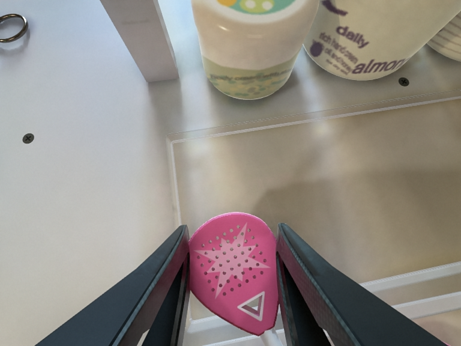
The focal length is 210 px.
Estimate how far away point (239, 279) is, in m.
0.09
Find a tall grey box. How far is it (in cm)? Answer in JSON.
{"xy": [155, 60], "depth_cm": 14.2}
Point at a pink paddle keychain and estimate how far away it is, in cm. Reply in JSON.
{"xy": [225, 303], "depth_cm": 8.8}
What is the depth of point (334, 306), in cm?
4.8
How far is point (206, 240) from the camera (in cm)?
9.4
